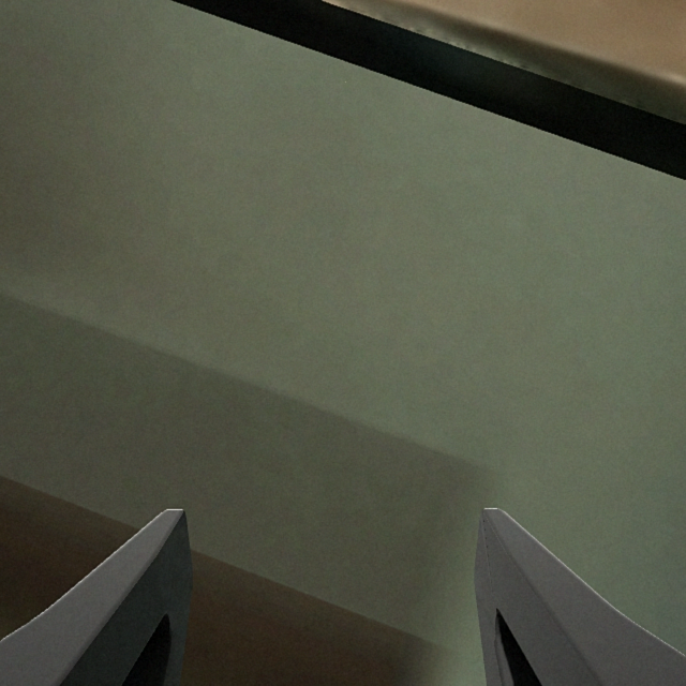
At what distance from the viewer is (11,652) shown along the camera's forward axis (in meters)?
0.07

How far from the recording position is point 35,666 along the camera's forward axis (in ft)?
0.22

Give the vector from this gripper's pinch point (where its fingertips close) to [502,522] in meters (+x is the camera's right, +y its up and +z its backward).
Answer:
(0.023, 0.005, 0.011)

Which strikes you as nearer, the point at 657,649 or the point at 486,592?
the point at 657,649

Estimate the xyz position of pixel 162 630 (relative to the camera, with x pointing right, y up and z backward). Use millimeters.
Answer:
(-24, -38, -99)

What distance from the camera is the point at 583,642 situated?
70 mm

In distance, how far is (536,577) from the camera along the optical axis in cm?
8.4

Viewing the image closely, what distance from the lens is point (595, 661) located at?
2.63 inches

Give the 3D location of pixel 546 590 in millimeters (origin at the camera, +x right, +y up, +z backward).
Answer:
(22, -27, -81)

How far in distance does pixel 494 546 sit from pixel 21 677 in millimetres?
59

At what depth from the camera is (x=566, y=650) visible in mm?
72

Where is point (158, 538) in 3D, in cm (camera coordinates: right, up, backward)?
(-2.4, -2.5, -9.6)

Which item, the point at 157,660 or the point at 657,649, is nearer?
the point at 657,649

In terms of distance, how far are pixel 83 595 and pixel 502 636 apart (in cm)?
5.4

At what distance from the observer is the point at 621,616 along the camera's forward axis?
75 millimetres

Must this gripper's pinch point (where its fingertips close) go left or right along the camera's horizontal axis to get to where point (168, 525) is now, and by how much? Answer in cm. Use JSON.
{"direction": "left", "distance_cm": 2.2}

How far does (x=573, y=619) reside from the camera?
0.245 ft

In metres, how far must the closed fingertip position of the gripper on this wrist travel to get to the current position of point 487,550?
0.02

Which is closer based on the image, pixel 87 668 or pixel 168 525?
pixel 87 668

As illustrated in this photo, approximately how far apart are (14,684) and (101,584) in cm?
1.9

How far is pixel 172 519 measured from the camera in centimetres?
10.3

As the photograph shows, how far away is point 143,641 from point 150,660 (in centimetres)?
1.3
